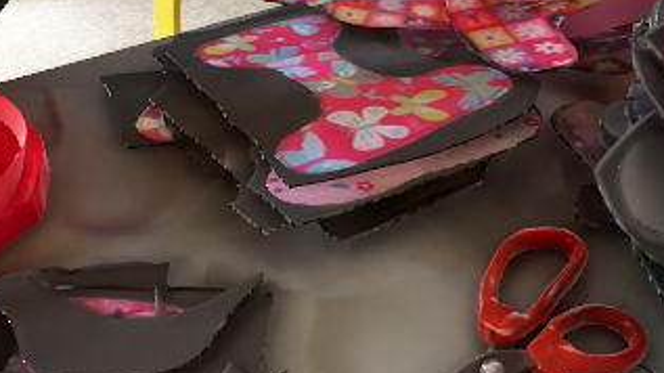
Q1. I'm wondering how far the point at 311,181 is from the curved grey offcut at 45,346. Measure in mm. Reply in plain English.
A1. Around 165 millimetres.

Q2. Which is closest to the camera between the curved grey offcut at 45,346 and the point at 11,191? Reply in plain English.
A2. The curved grey offcut at 45,346 is closer to the camera.

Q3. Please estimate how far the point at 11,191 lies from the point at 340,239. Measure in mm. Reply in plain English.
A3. My estimate is 189 millimetres.

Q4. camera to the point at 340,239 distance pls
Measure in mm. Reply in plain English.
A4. Looks like 380 millimetres.

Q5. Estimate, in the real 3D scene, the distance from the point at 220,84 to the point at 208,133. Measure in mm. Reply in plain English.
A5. Around 46 millimetres.

